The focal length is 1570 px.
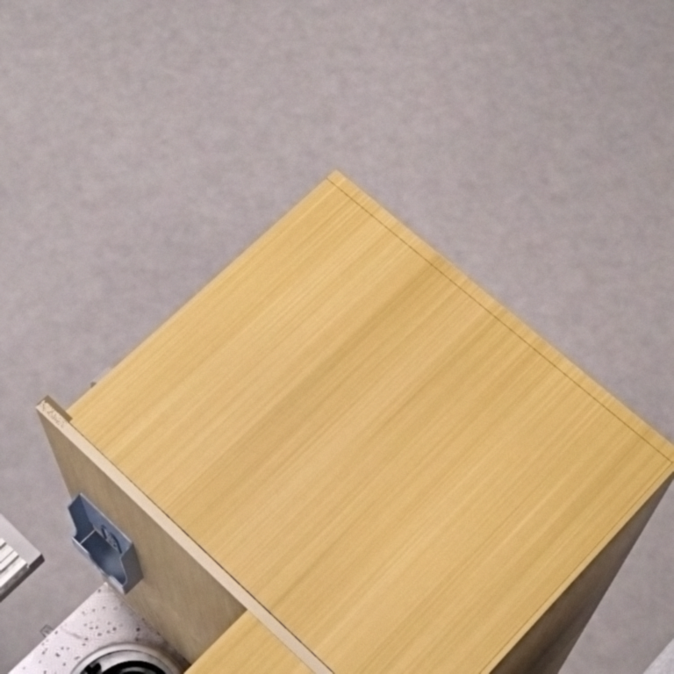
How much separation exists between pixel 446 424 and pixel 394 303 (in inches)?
4.42

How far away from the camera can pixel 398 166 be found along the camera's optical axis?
256.3 cm

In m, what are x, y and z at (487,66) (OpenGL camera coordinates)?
(0.254, 0.456, -2.652)

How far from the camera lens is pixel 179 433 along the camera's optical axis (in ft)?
3.99

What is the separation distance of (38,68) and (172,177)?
0.31 m

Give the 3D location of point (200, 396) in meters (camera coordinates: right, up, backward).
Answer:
(-0.107, -0.046, -1.231)

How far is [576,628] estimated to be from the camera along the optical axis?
1.56m

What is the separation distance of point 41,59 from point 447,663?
175.3 centimetres

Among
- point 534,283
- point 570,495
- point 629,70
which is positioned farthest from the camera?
point 629,70

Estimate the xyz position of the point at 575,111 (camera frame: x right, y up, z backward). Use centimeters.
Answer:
(39.6, 37.4, -261.5)

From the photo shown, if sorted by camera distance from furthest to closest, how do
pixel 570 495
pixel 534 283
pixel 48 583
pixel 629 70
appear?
1. pixel 629 70
2. pixel 534 283
3. pixel 48 583
4. pixel 570 495

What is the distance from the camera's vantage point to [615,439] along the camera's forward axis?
122.1 cm

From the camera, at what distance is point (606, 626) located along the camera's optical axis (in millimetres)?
2236

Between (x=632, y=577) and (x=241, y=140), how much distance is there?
0.94 metres

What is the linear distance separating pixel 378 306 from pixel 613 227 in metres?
1.33

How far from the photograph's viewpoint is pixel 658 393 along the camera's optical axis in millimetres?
2395

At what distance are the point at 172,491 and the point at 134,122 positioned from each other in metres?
1.49

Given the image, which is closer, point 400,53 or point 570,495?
point 570,495

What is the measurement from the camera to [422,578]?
1170mm

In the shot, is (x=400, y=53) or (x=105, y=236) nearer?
(x=105, y=236)

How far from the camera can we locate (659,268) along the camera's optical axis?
8.167ft

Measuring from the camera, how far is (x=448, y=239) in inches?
98.63

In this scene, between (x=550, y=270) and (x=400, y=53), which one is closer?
(x=550, y=270)
